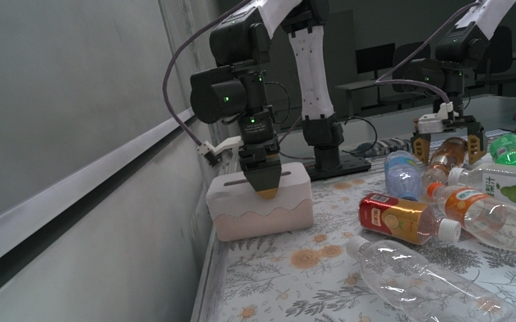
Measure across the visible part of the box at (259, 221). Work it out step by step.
Actual size ≈ 17.7 cm
Edge pixels: (215, 229), (313, 212)
Size in pixels = √((313 - 215)² + (229 - 212)²) = 99 px
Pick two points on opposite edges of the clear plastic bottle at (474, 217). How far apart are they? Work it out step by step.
Actual size ≈ 5.9 cm
Edge pixels: (469, 232), (484, 193)
Size in pixels = √((484 - 469)² + (232 - 193)²) = 42 px
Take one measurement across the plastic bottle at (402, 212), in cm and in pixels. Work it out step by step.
Actual size ≈ 5.9 cm
Edge pixels: (397, 237), (405, 199)
Size in pixels = √((405 - 397)² + (237 - 199)²) = 39 px
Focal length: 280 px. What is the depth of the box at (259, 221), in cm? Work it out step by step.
Distance from the camera = focal length · actual size / size in pixels = 280 · 17.7 / 99 = 50.1 cm
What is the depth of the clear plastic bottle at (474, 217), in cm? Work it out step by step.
Distance from the camera = focal length · actual size / size in pixels = 280 · 5.9 / 42 = 39.3 cm
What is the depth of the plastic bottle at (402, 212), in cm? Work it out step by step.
Distance from the camera = focal length · actual size / size in pixels = 280 · 5.9 / 39 = 42.4 cm
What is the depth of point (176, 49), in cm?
94.6
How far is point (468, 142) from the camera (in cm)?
56.6
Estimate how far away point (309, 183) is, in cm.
48.1
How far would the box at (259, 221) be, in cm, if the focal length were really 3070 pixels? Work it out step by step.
Distance from the camera = focal length · actual size / size in pixels = 3070 · 17.7 / 99 = 548.9 cm
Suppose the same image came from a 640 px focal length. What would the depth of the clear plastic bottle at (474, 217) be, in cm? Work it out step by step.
Distance from the camera = focal length · actual size / size in pixels = 640 · 5.9 / 42 = 89.9 cm
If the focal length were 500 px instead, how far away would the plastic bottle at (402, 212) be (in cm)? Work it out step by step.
Distance from the camera = focal length · actual size / size in pixels = 500 · 5.9 / 39 = 75.6 cm
